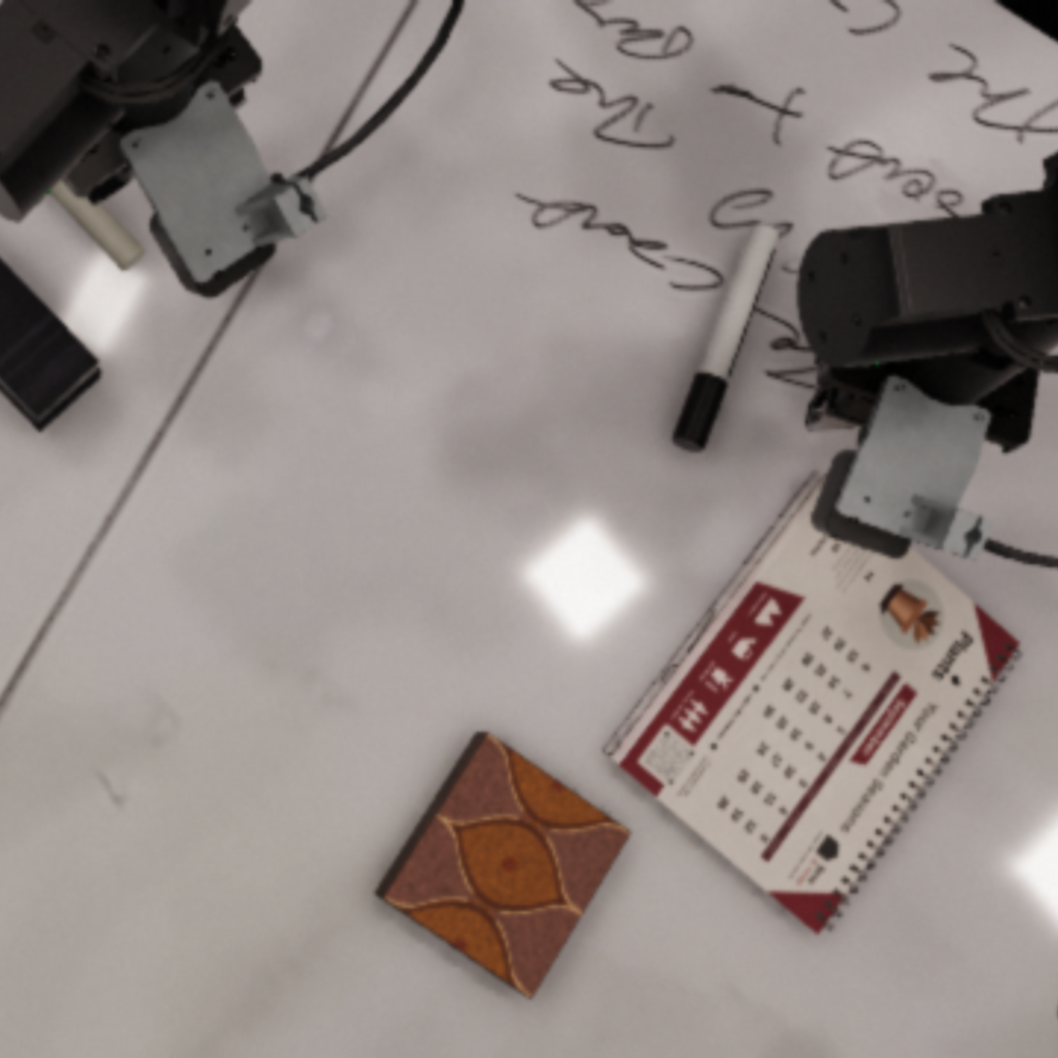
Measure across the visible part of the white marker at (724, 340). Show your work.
Physical span ~ 14.1 cm
Edge pixels: (686, 449), (766, 226)
Span in the image = sqrt((766 - 686)**2 + (449 - 226)**2) = 237 px
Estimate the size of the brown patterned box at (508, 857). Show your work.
Physical span ~ 10.3 cm
Edge pixels: (452, 946), (558, 779)
Span in the image = sqrt((558 - 452)**2 + (946 - 779)**2) = 198 px
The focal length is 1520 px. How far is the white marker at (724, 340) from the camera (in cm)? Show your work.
Depth = focal length * physical span / span in the image = 1520 * 14.1 / 237 = 90.4 cm
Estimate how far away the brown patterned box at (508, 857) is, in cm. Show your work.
Depth = focal length * physical span / span in the image = 1520 * 10.3 / 198 = 79.1 cm
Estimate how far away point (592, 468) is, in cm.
85.5
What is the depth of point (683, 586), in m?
0.857
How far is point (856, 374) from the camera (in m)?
0.709
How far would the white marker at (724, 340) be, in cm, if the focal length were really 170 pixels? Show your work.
Depth = focal length * physical span / span in the image = 170 * 14.1 / 237 = 10.1 cm
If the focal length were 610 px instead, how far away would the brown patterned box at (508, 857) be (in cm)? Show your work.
Depth = focal length * physical span / span in the image = 610 * 10.3 / 198 = 31.7 cm
